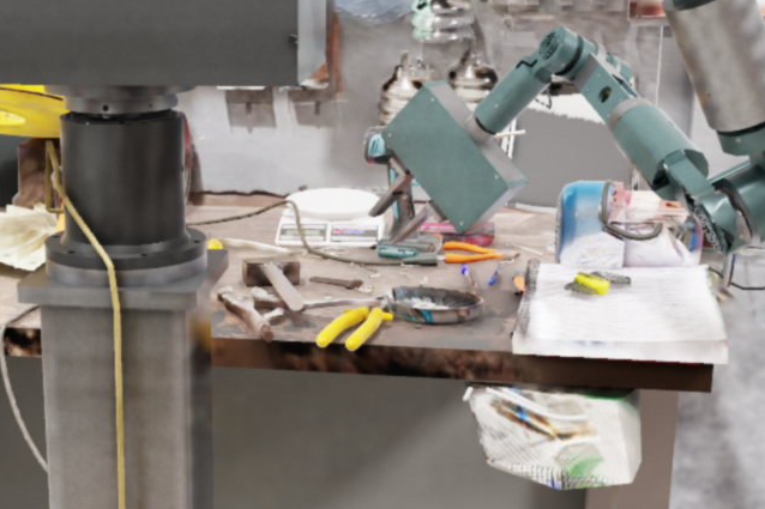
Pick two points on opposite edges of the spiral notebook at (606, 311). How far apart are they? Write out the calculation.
Physical size ≈ 20.9 cm
Opposite edges: (519, 308), (721, 315)
Apparent size = √((721 − 519)² + (315 − 308)²) = 202 px
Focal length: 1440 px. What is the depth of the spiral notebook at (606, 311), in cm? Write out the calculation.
Distance = focal length × physical size ÷ apparent size = 1440 × 20.9 ÷ 202 = 149.0 cm
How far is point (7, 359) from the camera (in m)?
2.433
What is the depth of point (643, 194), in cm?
172.5
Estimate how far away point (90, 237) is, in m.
1.140
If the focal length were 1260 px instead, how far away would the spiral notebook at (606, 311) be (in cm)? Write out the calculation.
Distance = focal length × physical size ÷ apparent size = 1260 × 20.9 ÷ 202 = 130.4 cm
